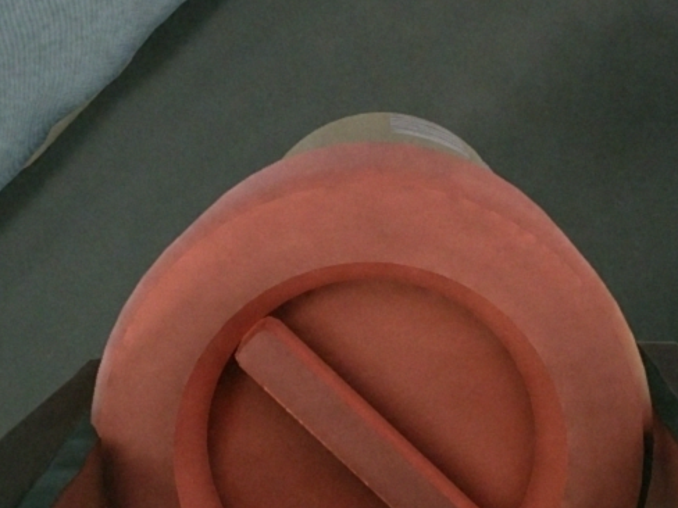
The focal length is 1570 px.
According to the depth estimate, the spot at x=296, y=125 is 35.8 centimetres from the camera.
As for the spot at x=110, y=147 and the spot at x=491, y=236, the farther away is the spot at x=110, y=147.
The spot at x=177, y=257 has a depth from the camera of 11.8 centimetres.
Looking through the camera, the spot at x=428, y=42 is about 35.2 centimetres away.
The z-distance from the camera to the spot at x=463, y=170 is 12.8 centimetres.
